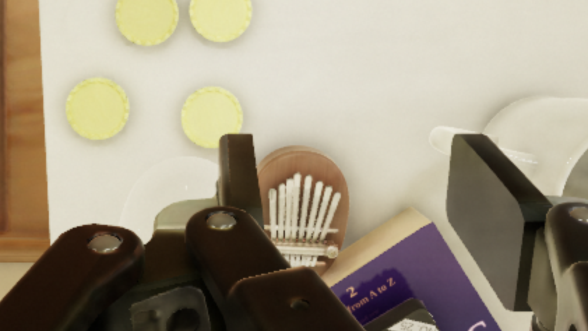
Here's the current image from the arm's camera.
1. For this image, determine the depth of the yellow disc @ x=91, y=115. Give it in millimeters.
371 mm
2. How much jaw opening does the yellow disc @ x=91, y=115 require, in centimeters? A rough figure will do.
3 cm
